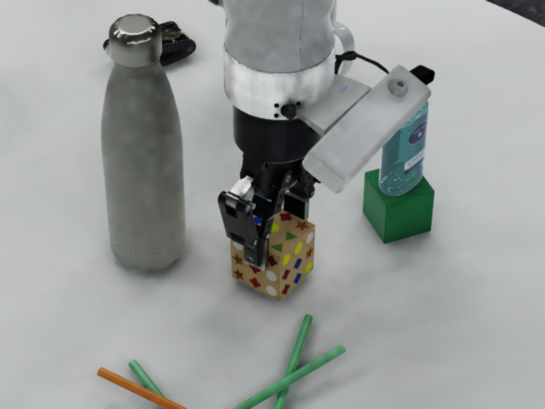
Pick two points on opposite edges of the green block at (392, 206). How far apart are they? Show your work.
True size ≈ 6.9 cm
Opposite edges: (362, 205), (433, 209)
Apparent size = √((433 − 362)² + (209 − 205)²) = 71 px
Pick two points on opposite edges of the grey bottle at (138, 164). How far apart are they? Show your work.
True size ≈ 6.9 cm
Opposite edges: (103, 167), (182, 161)
Apparent size = √((182 − 103)² + (167 − 161)²) = 79 px
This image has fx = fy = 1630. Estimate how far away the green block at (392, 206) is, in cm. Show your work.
Distance = focal length × true size / apparent size = 1630 × 6.9 / 71 = 158.4 cm
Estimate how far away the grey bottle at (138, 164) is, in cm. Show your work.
Distance = focal length × true size / apparent size = 1630 × 6.9 / 79 = 142.4 cm
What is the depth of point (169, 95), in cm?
136.5
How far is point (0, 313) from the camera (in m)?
1.433
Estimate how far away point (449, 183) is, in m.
1.565
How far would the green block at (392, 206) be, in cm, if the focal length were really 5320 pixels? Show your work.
Distance = focal length × true size / apparent size = 5320 × 6.9 / 71 = 517.0 cm
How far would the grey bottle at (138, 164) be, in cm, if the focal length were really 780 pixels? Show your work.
Distance = focal length × true size / apparent size = 780 × 6.9 / 79 = 68.1 cm
